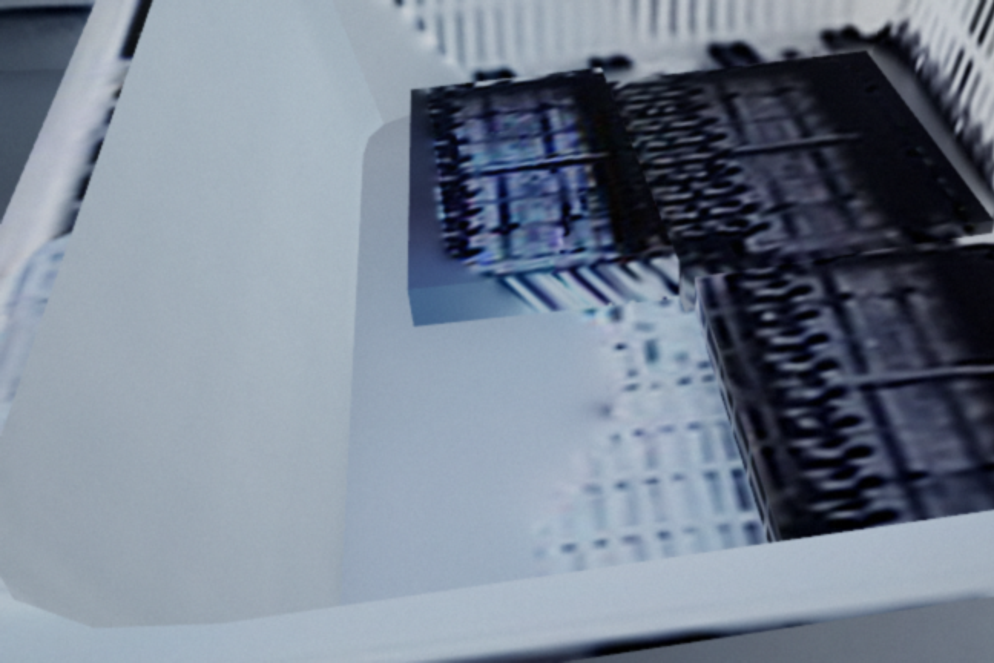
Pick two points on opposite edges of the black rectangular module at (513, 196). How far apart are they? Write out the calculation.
Physical size ≈ 8.0 cm
Endpoints: (408, 207), (647, 182)
Size in pixels = sqrt((647 - 408)^2 + (207 - 182)^2) = 240 px
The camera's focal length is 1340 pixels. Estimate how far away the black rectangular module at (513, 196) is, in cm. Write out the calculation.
Distance = focal length * physical size / size in pixels = 1340 * 8.0 / 240 = 44.7 cm
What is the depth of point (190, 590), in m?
0.26
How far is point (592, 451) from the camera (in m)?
0.37
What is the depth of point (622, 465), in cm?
36.6
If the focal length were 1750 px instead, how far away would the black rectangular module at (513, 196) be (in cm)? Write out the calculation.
Distance = focal length * physical size / size in pixels = 1750 * 8.0 / 240 = 58.3 cm
